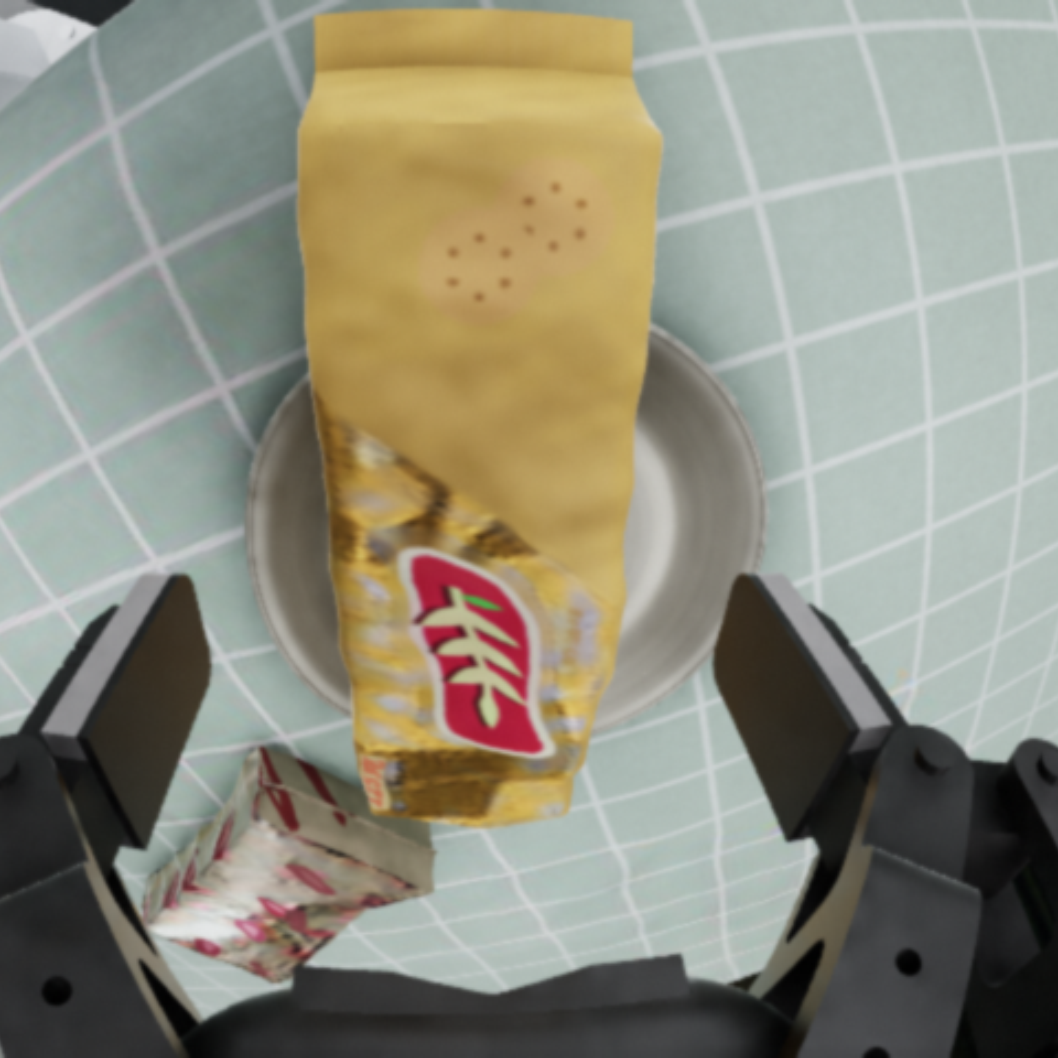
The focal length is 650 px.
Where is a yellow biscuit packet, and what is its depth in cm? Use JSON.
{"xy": [474, 424], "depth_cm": 10.4}
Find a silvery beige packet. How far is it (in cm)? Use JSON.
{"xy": [278, 913], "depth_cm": 22.8}
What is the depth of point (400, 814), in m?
0.16
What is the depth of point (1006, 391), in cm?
15.0
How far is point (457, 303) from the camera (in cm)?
9.3
